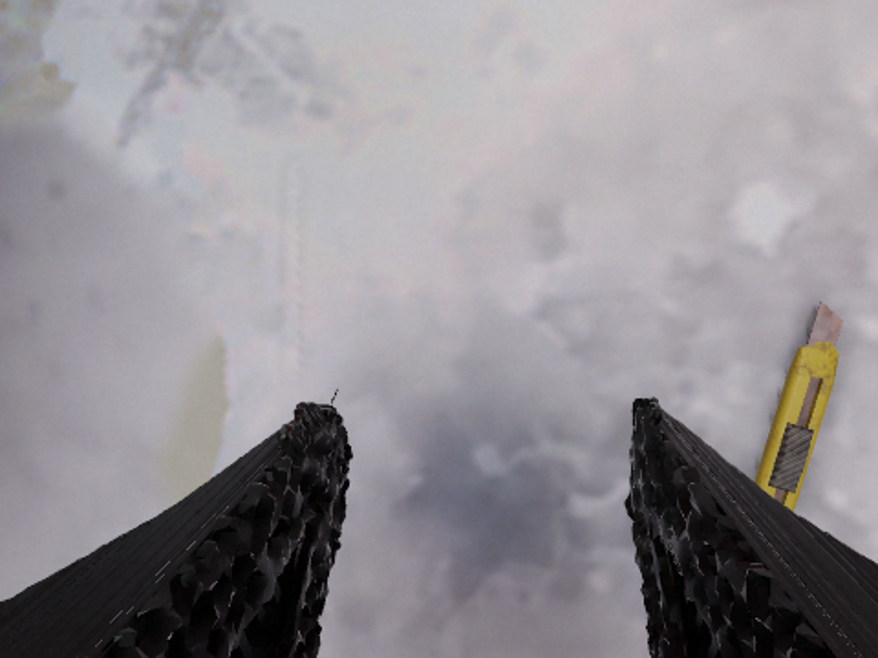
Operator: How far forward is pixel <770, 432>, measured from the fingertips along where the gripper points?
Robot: That'd be 79mm.
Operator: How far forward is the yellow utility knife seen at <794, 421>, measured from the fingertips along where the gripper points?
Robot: That'd be 78mm.
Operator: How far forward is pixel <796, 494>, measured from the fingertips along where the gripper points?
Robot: That'd be 65mm.
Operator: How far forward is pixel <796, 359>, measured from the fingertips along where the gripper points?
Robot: That'd be 91mm.
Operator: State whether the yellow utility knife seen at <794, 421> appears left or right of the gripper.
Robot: Right, judging by the image.
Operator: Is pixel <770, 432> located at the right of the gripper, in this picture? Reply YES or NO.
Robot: YES
